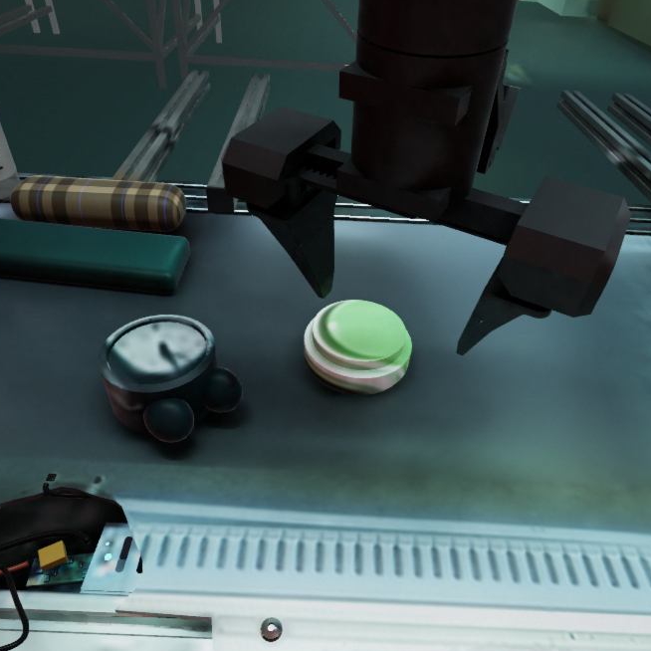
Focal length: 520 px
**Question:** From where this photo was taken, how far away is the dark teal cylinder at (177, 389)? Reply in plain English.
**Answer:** The depth is 323 mm.

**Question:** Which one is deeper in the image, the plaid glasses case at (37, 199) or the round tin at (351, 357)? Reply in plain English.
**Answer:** The plaid glasses case is the more distant one.

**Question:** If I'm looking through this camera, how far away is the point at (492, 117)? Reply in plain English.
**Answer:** Estimated at 229 mm.

